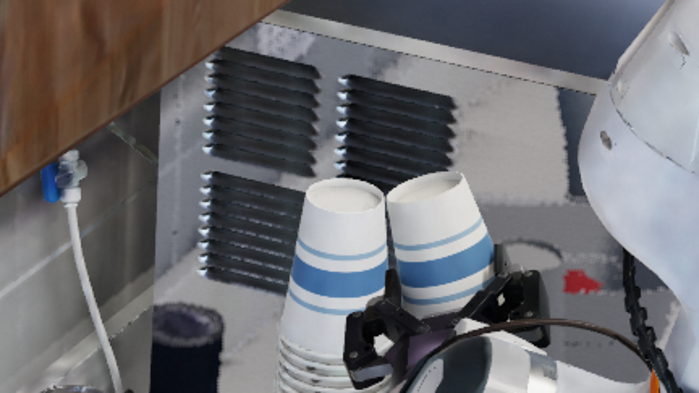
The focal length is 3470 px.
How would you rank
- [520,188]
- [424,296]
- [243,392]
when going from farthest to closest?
[243,392] > [520,188] > [424,296]

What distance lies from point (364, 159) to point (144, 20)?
64.9 cm

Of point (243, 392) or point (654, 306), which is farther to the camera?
point (243, 392)

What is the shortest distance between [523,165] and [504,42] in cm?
9.3

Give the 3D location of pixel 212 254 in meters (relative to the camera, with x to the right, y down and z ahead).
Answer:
(-0.107, 0.046, 2.724)

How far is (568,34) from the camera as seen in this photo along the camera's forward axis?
259.8 cm

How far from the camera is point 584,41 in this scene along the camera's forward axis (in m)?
2.59

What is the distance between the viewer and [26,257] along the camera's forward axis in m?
2.71

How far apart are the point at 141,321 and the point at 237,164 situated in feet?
0.85

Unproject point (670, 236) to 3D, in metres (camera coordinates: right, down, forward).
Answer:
(0.188, 0.024, 2.025)

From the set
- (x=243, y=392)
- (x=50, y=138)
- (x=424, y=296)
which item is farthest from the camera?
(x=243, y=392)

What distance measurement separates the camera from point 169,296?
9.027 feet

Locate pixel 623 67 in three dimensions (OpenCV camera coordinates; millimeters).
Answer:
(159, -75, 2010)

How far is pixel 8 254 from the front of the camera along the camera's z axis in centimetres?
268.0

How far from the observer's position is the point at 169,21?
2.03 m

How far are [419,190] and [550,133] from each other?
148mm

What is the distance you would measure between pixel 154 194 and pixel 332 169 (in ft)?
0.97

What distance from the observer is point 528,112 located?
2.56 metres

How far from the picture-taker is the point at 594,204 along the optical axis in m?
2.04

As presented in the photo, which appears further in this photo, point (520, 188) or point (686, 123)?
point (520, 188)

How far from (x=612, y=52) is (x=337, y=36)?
20.7cm

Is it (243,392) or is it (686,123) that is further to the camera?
(243,392)

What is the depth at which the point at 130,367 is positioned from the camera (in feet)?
9.47
